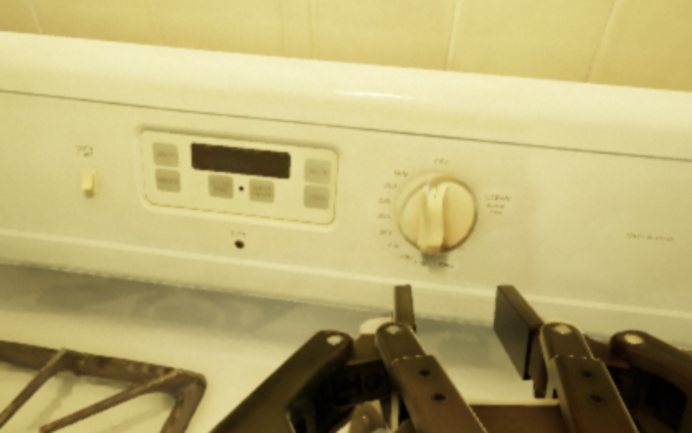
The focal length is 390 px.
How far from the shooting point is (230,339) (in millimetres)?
394

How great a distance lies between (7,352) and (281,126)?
14.33 inches

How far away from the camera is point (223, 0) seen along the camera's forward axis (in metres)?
0.336

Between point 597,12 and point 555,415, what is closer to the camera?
point 555,415

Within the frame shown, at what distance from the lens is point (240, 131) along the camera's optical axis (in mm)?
274

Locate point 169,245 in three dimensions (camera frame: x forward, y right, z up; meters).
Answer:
(0.308, -0.133, -0.025)

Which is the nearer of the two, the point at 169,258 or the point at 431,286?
the point at 431,286

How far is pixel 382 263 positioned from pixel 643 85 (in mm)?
251

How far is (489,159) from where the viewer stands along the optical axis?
0.247 m

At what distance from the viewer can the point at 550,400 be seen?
0.283 feet

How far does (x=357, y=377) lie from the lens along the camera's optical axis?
0.111m

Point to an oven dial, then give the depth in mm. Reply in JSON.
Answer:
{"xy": [443, 220], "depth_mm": 243}

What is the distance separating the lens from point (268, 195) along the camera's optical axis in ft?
0.937

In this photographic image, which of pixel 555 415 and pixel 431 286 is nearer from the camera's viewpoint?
pixel 555 415

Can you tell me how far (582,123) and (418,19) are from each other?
15.1 centimetres

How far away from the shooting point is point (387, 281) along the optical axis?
28.2 centimetres

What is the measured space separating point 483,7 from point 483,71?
0.045 meters

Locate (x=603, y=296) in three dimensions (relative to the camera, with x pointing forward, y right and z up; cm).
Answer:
(25.8, 18.4, -5.8)
